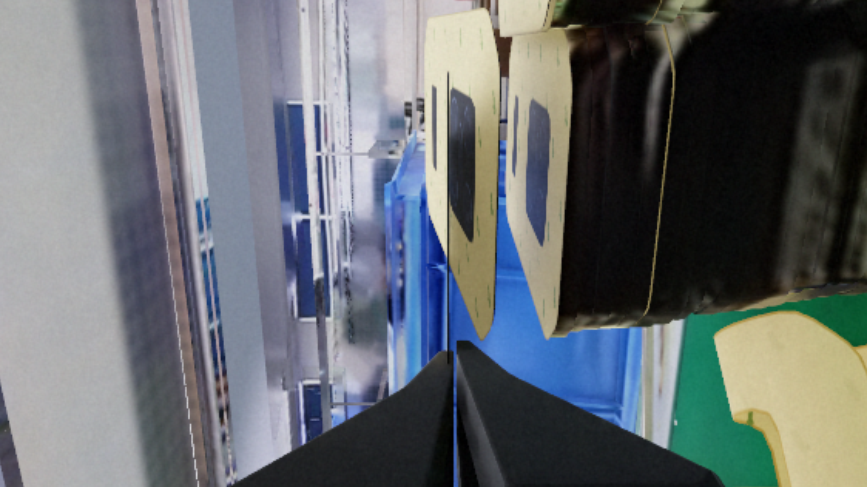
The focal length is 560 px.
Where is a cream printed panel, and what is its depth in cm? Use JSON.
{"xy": [479, 114], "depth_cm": 14.9}
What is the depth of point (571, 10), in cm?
13.3
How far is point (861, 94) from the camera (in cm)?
13.8
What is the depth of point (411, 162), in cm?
51.0
